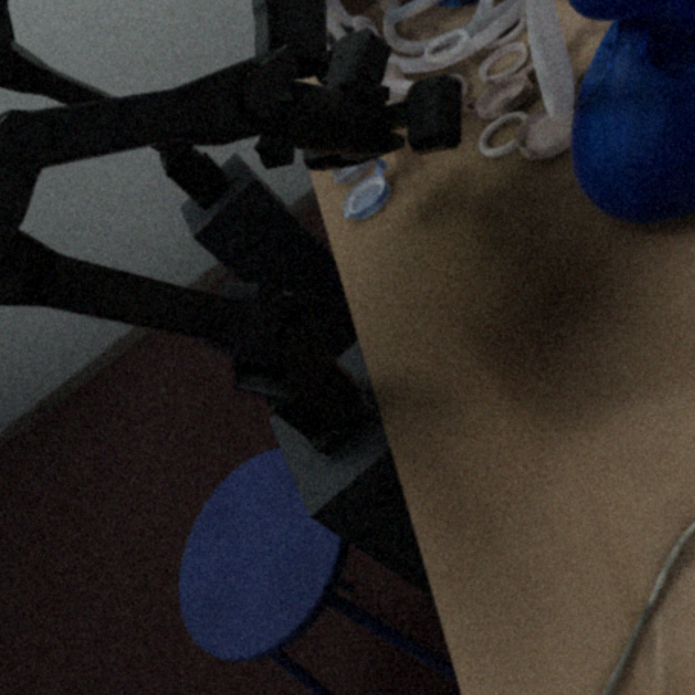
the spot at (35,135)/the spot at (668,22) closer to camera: the spot at (35,135)
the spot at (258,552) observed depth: 1035 millimetres
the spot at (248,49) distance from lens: 2034 millimetres
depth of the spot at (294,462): 665 millimetres
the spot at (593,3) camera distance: 495 millimetres
